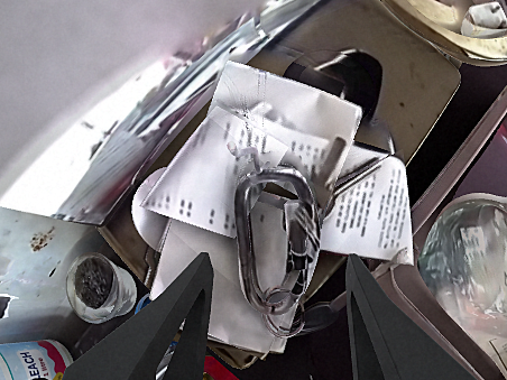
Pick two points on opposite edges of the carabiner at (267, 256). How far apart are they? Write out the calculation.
Real span ≈ 4.3 cm
Edge pixels: (239, 267), (320, 238)
Apparent span = √((320 - 239)² + (267 - 238)²) = 86 px
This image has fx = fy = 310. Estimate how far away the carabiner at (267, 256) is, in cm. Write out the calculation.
Distance from the camera = focal length × real span / apparent span = 310 × 4.3 / 86 = 15.5 cm
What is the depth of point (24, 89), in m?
0.072
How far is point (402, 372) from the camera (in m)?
0.062
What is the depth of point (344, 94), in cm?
19.3
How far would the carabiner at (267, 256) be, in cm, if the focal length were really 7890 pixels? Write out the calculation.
Distance from the camera = focal length × real span / apparent span = 7890 × 4.3 / 86 = 394.5 cm
